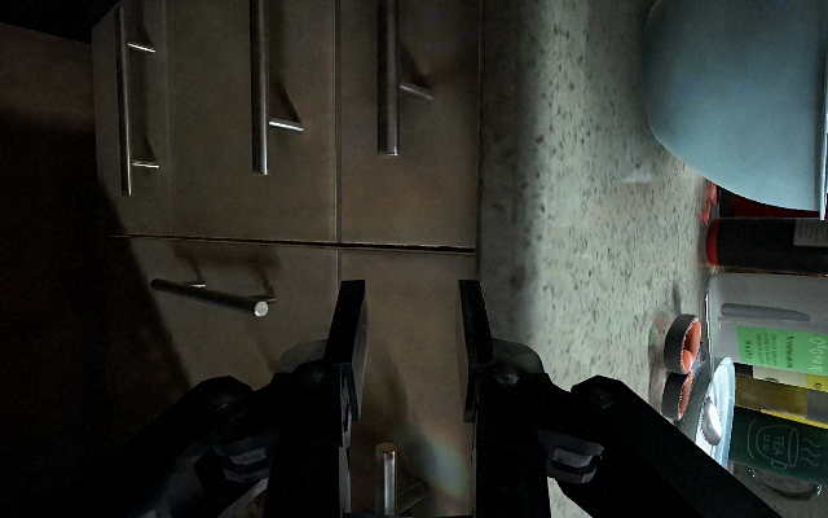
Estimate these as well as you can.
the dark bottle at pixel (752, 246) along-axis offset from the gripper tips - 22cm
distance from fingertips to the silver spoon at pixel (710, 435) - 42cm
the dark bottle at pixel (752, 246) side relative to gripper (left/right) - Right
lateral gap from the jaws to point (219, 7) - 18cm to the left
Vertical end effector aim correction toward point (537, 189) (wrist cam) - Up
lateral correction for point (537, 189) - 5cm to the right
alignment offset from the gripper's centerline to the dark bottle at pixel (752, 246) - 29cm to the right, then 10cm down
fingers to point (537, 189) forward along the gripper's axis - 5cm
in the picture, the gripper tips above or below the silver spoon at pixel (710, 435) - Above
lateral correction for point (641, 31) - 13cm to the right
